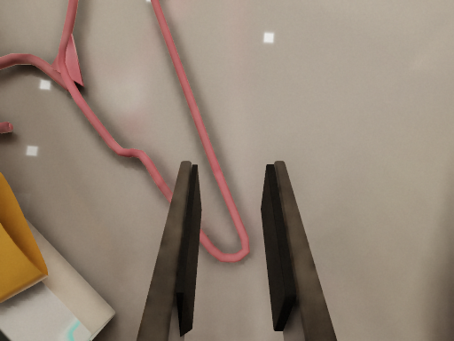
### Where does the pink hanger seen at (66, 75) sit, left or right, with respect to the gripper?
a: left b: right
a: left

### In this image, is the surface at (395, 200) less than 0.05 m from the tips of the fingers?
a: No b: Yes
a: No

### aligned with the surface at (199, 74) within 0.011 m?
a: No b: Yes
a: No

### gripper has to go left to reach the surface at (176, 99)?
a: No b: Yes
b: Yes

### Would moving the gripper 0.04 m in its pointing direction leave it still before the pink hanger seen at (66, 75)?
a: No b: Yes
b: Yes

